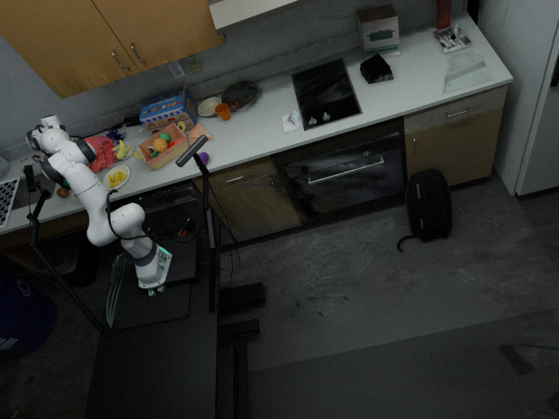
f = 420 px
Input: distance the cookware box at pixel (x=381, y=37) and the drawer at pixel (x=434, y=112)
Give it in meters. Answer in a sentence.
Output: Taking depth into account, the cookware box at pixel (x=381, y=37) and the drawer at pixel (x=434, y=112) are 0.51 m apart.
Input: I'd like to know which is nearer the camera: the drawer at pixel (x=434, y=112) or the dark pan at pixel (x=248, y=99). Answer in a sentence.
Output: Looking at the drawer at pixel (x=434, y=112) and the dark pan at pixel (x=248, y=99), the camera sits closer to the drawer.
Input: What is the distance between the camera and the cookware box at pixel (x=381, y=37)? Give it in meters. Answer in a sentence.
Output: Seen from the camera, the cookware box at pixel (x=381, y=37) lies at a depth of 2.25 m.
